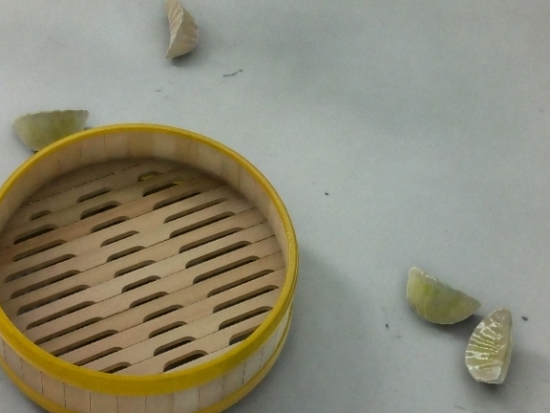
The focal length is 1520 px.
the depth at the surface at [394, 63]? 124.7 centimetres
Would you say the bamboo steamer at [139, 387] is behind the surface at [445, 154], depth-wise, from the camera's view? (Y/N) N
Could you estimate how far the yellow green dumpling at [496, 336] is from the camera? 107.2 centimetres
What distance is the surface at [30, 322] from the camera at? 104.5 centimetres
